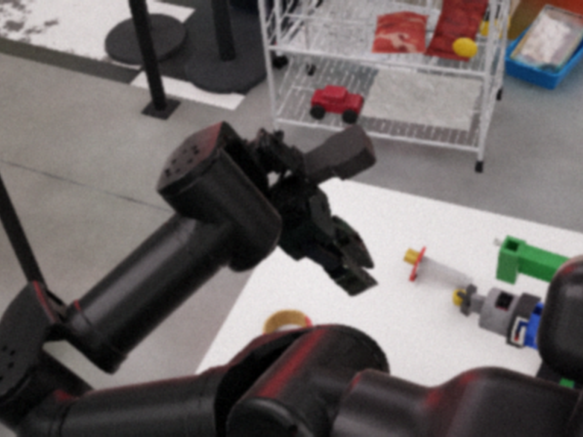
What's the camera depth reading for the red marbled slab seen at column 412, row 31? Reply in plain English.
The depth is 249 cm.
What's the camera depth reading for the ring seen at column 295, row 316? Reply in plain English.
The depth is 139 cm.
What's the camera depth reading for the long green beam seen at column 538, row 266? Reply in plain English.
The depth is 114 cm.
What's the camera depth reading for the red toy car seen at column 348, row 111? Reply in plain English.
The depth is 272 cm.
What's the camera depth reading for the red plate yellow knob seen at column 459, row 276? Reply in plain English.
The depth is 142 cm.
